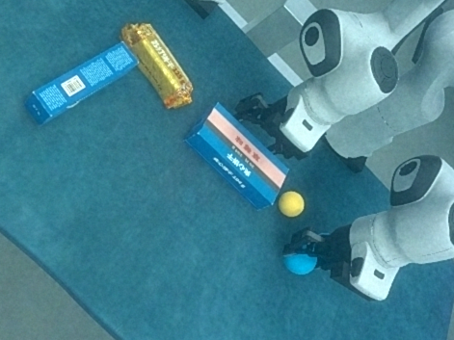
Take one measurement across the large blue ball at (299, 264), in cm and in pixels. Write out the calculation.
Physical span ≈ 5.5 cm
Opposite edges: (285, 264), (316, 264)
Apparent span = 316 - 285 = 31 px
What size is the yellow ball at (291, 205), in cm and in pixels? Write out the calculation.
Physical span ≈ 4.9 cm
Opposite edges: (291, 191), (291, 216)
Apparent span = 216 - 191 = 25 px
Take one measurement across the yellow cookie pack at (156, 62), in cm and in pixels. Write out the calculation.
Physical span ≈ 18.1 cm
Opposite edges: (128, 22), (185, 103)
Apparent span = √((185 - 128)² + (103 - 22)²) = 99 px
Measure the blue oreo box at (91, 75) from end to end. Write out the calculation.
Physical span ≈ 20.8 cm
Opposite edges: (29, 113), (130, 52)
Apparent span = √((130 - 29)² + (113 - 52)²) = 118 px
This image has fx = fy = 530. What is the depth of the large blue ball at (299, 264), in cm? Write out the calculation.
Depth = focal length · physical span / apparent span = 530 · 5.5 / 31 = 94.0 cm
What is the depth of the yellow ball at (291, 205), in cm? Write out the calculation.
Depth = focal length · physical span / apparent span = 530 · 4.9 / 25 = 103.9 cm
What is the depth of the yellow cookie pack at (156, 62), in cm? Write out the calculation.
Depth = focal length · physical span / apparent span = 530 · 18.1 / 99 = 96.9 cm
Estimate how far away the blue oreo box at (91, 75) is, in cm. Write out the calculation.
Depth = focal length · physical span / apparent span = 530 · 20.8 / 118 = 93.4 cm
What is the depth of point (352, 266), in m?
0.837
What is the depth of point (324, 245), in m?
0.913
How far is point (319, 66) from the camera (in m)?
0.854
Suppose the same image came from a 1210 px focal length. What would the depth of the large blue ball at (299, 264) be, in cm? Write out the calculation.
Depth = focal length · physical span / apparent span = 1210 · 5.5 / 31 = 214.7 cm
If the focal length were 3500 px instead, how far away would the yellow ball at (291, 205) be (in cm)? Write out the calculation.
Depth = focal length · physical span / apparent span = 3500 · 4.9 / 25 = 686.0 cm
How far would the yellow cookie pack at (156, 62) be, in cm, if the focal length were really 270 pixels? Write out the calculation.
Depth = focal length · physical span / apparent span = 270 · 18.1 / 99 = 49.4 cm
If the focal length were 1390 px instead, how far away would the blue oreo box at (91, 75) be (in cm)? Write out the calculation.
Depth = focal length · physical span / apparent span = 1390 · 20.8 / 118 = 245.0 cm
